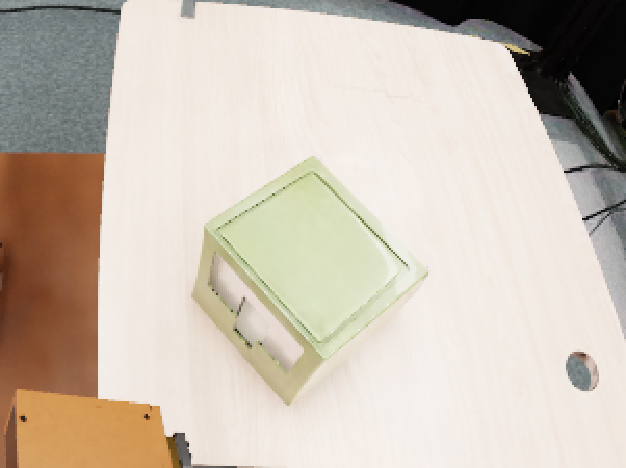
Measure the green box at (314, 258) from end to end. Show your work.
True size: about 17.0 cm
Endpoints: (224, 335), (370, 211)
Size in the image = sqrt((370 - 224)^2 + (335 - 211)^2) = 192 px
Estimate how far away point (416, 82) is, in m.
0.793
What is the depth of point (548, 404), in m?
0.594
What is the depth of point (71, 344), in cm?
84.6
